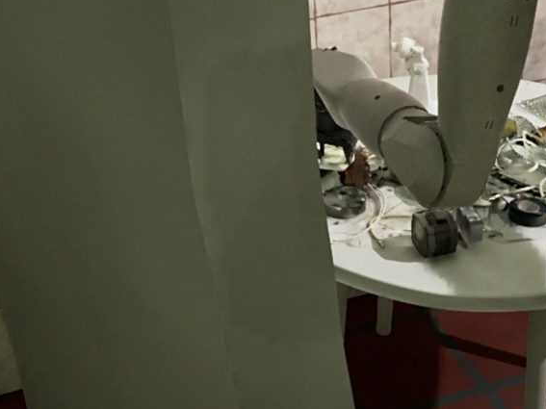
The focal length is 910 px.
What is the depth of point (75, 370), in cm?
192.5
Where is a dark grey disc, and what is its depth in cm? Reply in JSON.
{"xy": [348, 198], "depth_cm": 177.2}
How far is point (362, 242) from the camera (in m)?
1.682
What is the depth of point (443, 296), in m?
1.538
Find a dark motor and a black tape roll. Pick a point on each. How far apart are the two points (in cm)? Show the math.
Dark motor: at (429, 237), depth ≈ 159.4 cm
Black tape roll: at (534, 213), depth ≈ 171.3 cm
Offset across the image ≈ 21.9 cm
Depth offset = 171.3 - 159.4 = 11.9 cm
Straight-line distance = √(offset across the image² + depth offset²) = √(21.9² + 11.9²) = 24.9 cm
